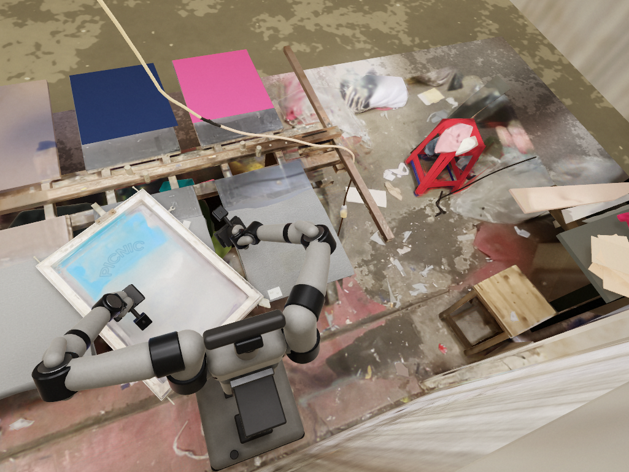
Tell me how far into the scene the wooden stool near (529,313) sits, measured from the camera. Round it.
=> 2.0 meters
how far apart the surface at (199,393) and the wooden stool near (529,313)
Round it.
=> 1.7 meters
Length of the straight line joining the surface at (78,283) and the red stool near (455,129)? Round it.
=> 2.4 meters
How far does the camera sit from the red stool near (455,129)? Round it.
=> 2.6 meters
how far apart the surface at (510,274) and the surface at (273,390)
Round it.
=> 1.7 meters
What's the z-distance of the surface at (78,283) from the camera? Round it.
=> 1.4 meters
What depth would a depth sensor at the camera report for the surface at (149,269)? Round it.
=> 1.4 meters
